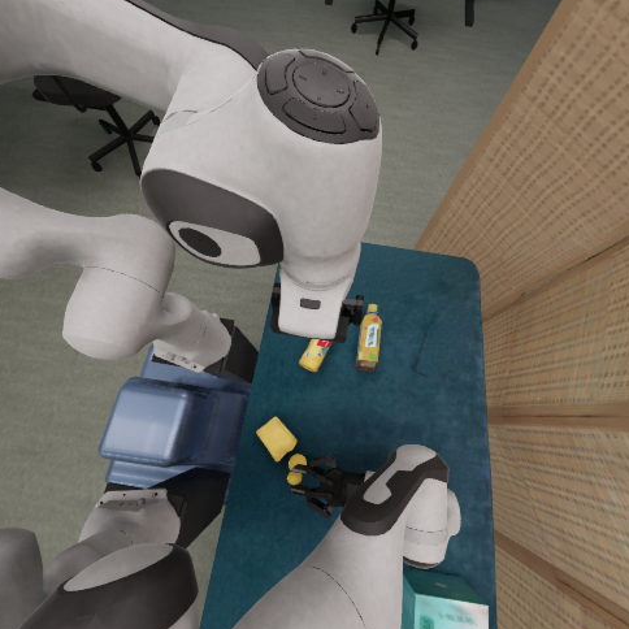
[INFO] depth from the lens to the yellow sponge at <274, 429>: 61.7 centimeters
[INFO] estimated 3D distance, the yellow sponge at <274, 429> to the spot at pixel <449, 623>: 56.0 centimeters
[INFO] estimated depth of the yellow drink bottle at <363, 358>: 67.3 centimeters
